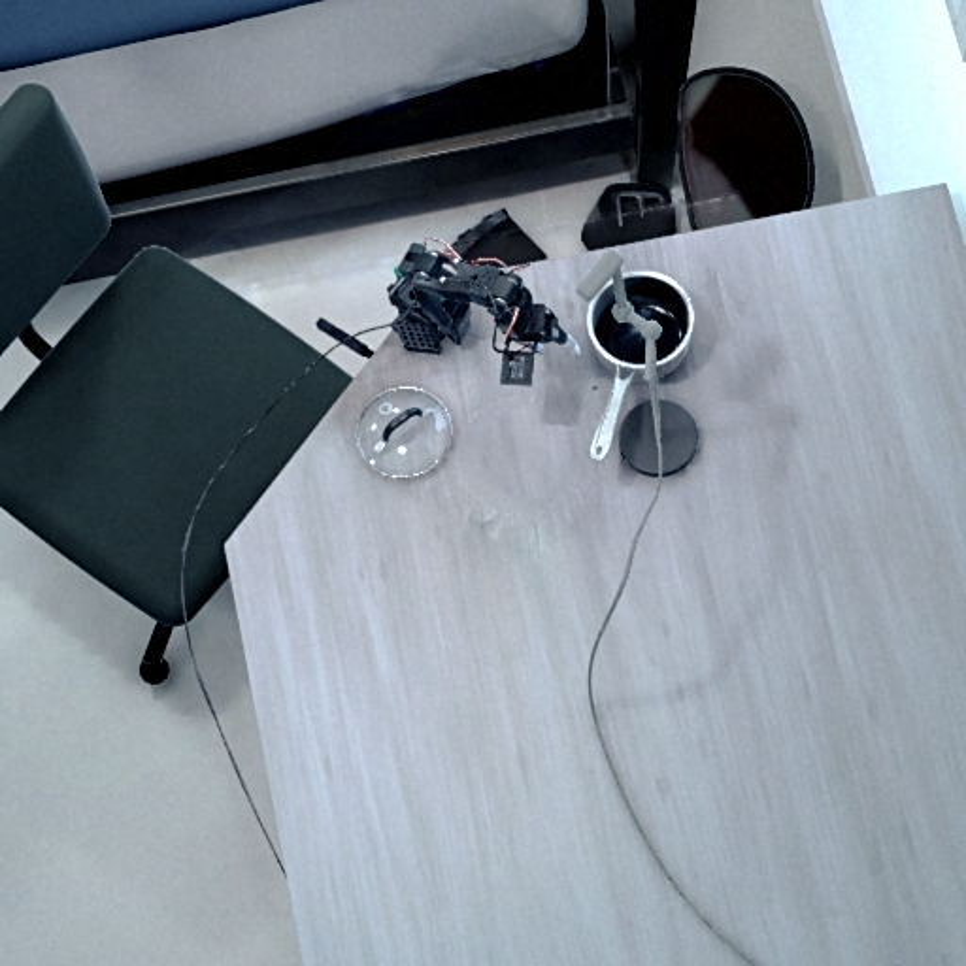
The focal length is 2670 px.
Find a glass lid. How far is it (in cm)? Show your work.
Position in the image: (412, 427)
Edges: (383, 475), (425, 390)
Size in the image = sqrt((425 - 383)^2 + (475 - 390)^2) = 95 px
True size ≈ 14.6 cm
Depth = focal length * true size / size in the image = 2670 * 14.6 / 95 = 410.3 cm
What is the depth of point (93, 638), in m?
4.698
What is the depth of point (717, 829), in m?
3.738
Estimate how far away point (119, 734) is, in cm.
463.2
